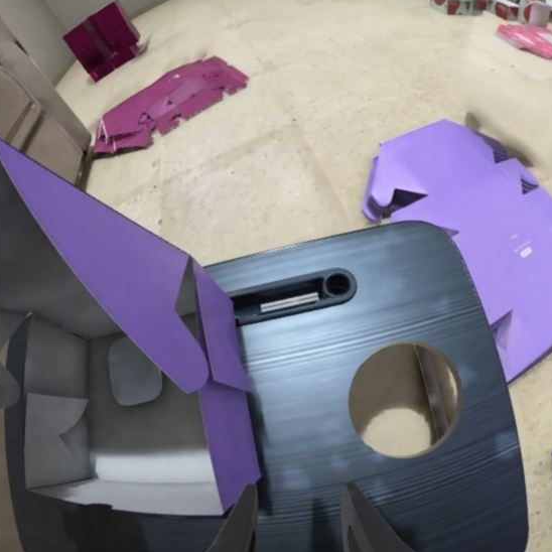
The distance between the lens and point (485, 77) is 54.2 cm.
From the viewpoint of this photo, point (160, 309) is 11.8 cm away.
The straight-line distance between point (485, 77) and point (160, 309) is 91.3 cm.
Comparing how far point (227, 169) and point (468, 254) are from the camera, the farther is point (227, 169).
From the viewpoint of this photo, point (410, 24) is 72.8 cm away.
